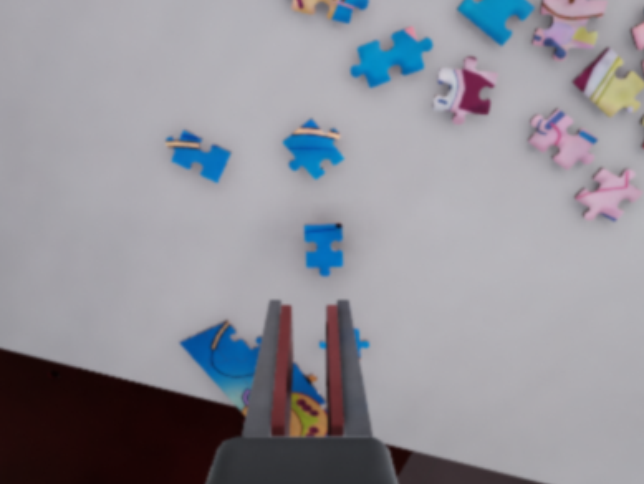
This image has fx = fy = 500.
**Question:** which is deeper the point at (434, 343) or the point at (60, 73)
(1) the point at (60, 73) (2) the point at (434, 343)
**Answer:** 2

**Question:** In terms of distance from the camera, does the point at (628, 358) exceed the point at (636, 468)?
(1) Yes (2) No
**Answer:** 2

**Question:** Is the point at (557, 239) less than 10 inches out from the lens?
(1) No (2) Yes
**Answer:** 2

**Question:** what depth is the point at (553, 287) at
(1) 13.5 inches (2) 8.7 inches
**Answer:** 2

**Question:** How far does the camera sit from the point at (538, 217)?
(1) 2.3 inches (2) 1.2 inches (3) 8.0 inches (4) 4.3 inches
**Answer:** 3

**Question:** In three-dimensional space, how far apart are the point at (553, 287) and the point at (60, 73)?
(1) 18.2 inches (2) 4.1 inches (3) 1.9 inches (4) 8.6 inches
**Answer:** 4

